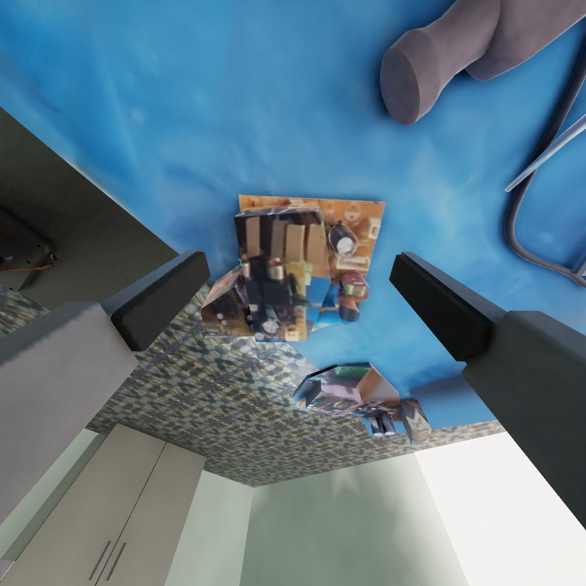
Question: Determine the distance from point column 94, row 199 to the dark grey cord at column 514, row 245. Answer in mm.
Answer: 553 millimeters

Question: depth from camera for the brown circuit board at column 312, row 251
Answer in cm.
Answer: 10.2 centimeters

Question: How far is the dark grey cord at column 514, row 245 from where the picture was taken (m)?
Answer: 0.119 meters

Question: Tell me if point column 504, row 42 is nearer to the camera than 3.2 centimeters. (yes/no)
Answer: no

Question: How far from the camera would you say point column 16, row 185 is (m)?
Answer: 0.325 meters

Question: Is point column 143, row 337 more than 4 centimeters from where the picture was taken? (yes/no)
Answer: yes

